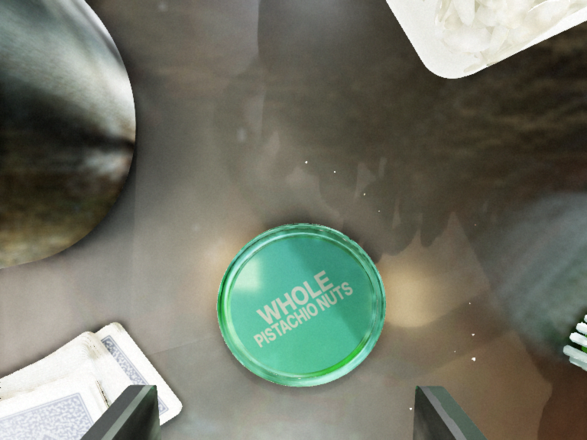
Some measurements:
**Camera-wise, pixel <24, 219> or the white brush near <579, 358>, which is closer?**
Pixel <24, 219>

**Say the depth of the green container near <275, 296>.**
About 9.7 cm

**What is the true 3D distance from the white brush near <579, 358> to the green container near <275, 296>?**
About 15.9 cm

